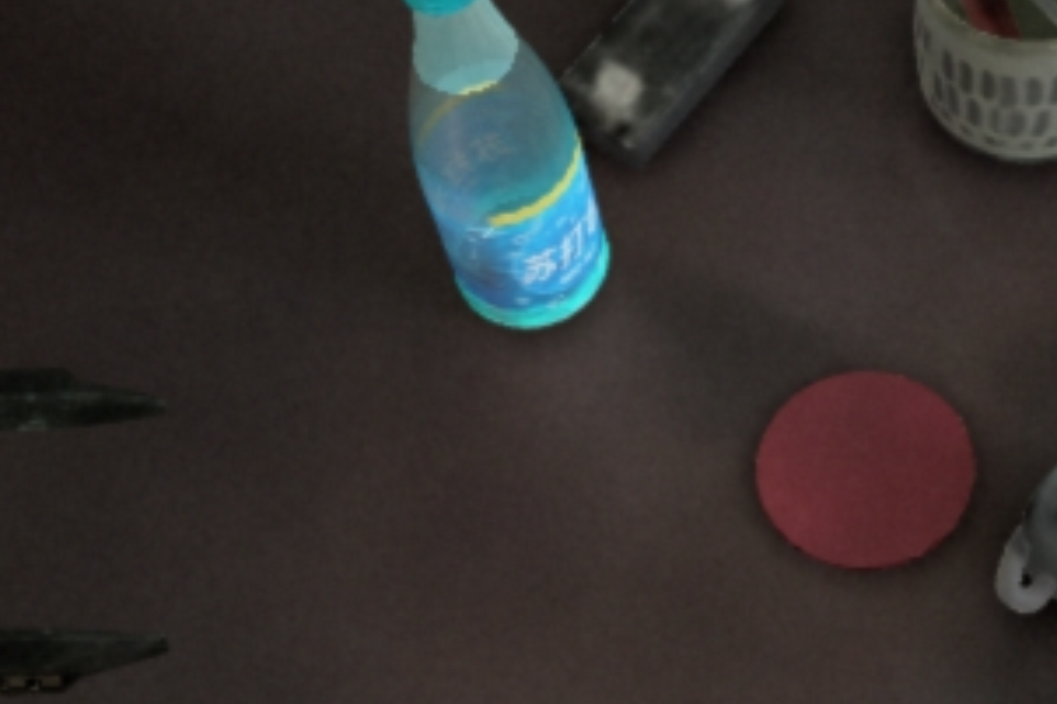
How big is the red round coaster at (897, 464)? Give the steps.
Actual span: about 9.0 cm
Edges: (756, 471), (972, 471)
Apparent span = 972 - 756 = 216 px
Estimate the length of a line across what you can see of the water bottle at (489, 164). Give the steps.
Actual span: about 6.5 cm
Edges: (423, 187), (577, 136)
Apparent span = sqrt((577 - 423)^2 + (187 - 136)^2) = 162 px
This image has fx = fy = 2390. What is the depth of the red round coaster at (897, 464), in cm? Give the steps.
Depth = focal length * actual span / apparent span = 2390 * 9.0 / 216 = 99.6 cm
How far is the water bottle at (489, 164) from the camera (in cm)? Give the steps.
Depth = focal length * actual span / apparent span = 2390 * 6.5 / 162 = 95.9 cm
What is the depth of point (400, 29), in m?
1.141
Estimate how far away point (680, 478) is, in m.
1.004
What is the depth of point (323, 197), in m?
1.096
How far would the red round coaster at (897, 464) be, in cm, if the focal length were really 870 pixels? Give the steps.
Depth = focal length * actual span / apparent span = 870 * 9.0 / 216 = 36.2 cm
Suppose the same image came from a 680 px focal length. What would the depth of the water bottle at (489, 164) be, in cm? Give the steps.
Depth = focal length * actual span / apparent span = 680 * 6.5 / 162 = 27.3 cm
